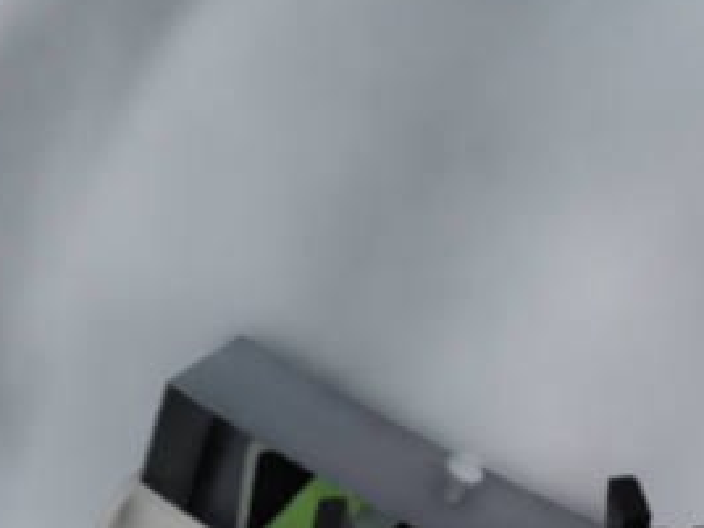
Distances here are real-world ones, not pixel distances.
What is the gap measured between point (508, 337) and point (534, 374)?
1.9 cm

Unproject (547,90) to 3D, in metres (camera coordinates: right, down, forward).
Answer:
(0.073, -0.065, 0.242)

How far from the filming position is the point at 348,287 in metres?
0.288

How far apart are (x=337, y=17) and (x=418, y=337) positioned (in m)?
0.136

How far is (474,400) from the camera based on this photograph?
28.0cm

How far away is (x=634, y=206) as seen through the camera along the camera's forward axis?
0.240m

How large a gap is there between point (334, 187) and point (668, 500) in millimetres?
195

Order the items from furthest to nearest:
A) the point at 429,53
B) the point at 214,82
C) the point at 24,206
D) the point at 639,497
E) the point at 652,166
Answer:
the point at 24,206
the point at 214,82
the point at 429,53
the point at 652,166
the point at 639,497

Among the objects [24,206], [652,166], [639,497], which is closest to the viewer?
[639,497]

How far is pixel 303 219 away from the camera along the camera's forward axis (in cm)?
28.9

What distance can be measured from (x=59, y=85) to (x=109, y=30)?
43 millimetres

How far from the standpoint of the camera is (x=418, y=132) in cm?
26.3

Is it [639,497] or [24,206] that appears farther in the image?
[24,206]

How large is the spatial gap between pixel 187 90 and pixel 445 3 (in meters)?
0.122

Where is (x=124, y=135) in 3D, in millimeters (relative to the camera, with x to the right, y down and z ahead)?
(-110, -59, 313)

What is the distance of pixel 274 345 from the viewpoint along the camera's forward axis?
0.307 m

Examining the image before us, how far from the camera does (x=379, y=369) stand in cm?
29.1

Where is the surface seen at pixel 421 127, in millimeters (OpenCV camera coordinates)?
(27, -53, 262)

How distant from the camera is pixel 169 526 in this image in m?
0.265

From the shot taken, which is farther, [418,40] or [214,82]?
[214,82]

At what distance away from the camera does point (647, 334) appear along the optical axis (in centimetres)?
24.9

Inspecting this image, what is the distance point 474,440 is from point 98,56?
25.0 cm

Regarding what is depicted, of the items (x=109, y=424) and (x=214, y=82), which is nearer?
(x=214, y=82)
